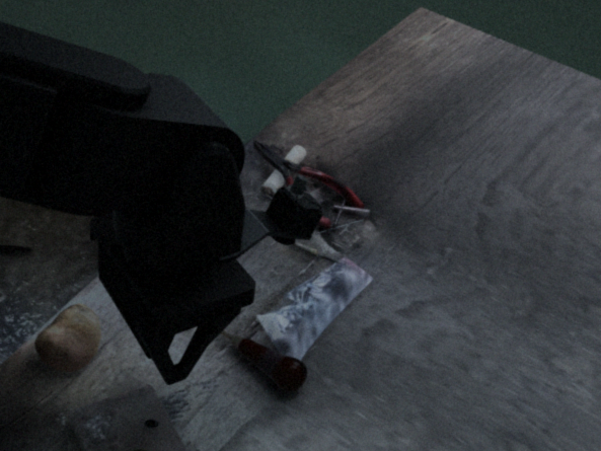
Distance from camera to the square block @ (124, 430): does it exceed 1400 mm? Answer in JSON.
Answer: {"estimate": false}
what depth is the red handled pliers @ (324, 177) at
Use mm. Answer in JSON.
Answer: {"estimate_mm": 982}
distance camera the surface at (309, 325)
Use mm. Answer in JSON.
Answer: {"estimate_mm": 863}
